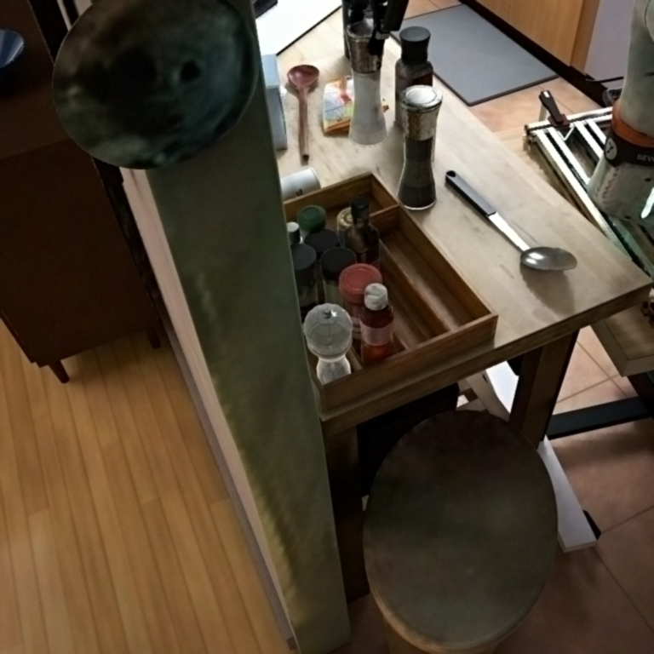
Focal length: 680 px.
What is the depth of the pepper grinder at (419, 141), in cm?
108.8
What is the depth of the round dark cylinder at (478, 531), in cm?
106.7
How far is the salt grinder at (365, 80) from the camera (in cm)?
105.4
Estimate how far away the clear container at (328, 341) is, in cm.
88.1
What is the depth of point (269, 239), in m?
0.613
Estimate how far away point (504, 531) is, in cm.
107.3
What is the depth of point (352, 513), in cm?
129.3
